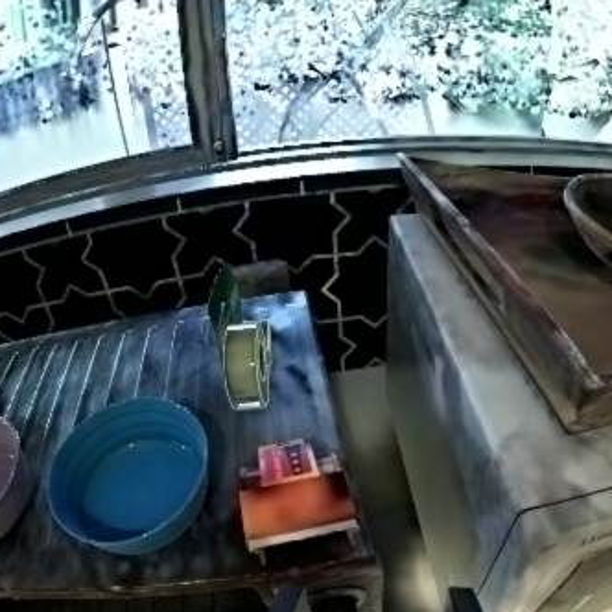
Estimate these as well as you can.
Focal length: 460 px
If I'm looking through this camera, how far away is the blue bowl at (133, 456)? 31.8 cm.
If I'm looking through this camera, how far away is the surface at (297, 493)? 21.0 cm.
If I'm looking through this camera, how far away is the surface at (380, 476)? 56.7 cm.
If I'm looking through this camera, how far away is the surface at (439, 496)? 37.1 cm.
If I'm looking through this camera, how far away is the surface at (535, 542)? 18.6 cm.
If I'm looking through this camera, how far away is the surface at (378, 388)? 70.2 cm.
